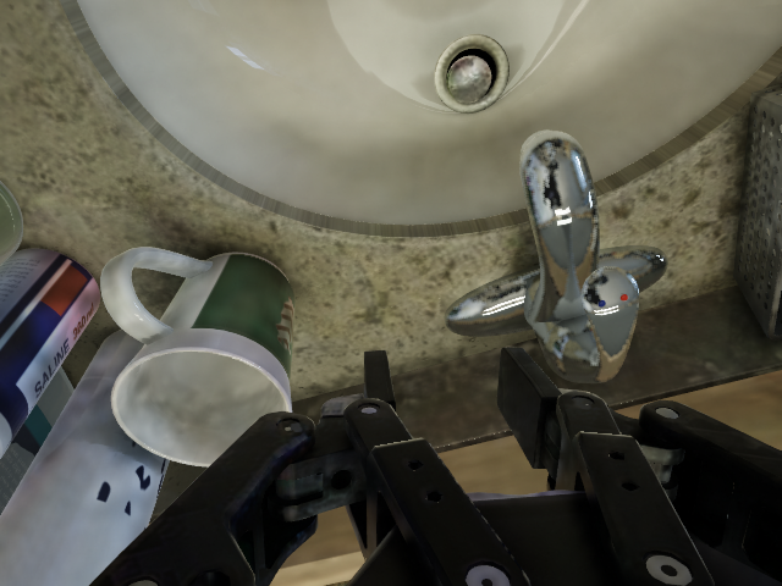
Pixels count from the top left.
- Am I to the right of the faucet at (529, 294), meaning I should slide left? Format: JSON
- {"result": false}
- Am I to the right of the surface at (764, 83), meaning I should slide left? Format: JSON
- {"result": false}
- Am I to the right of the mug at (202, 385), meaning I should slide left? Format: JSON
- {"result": true}
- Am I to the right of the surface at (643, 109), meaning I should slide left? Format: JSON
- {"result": false}
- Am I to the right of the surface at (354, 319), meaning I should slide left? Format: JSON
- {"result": true}
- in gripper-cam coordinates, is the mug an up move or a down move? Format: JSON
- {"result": "down"}
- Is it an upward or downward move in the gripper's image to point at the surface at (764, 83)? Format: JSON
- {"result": "up"}
